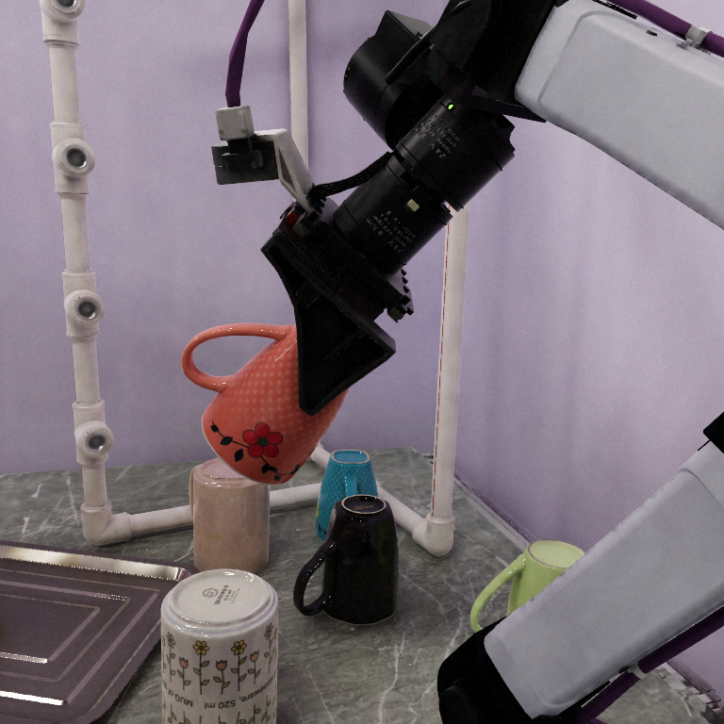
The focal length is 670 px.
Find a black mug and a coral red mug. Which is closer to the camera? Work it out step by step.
Black mug: at (357, 565), depth ≈ 66.2 cm
Coral red mug: at (245, 440), depth ≈ 45.1 cm
Depths: 45.1 < 66.2
Closer to the camera: coral red mug
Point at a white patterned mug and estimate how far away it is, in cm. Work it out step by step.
Position in the image: (205, 655)
Edge pixels: (161, 646), (278, 646)
Size in pixels = 278 − 161 = 117 px
True size ≈ 8.6 cm
Distance from the camera = focal length × true size / size in pixels = 670 × 8.6 / 117 = 49.2 cm
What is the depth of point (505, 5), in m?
0.329
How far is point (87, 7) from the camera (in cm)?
91.1
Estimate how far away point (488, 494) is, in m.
1.072
